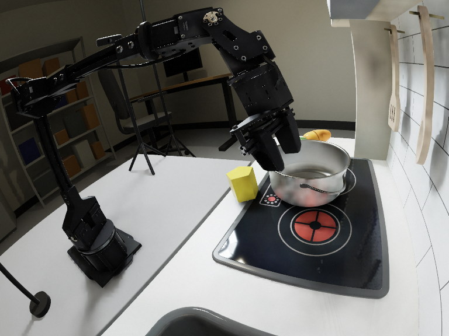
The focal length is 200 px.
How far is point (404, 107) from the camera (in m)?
0.193
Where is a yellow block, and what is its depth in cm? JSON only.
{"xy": [246, 185], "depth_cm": 27.0}
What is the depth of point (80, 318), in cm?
22.0
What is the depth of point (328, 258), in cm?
16.5
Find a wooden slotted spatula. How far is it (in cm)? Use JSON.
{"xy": [394, 116], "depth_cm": 19.9}
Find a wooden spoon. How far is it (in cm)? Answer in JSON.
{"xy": [429, 92], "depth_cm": 9.3}
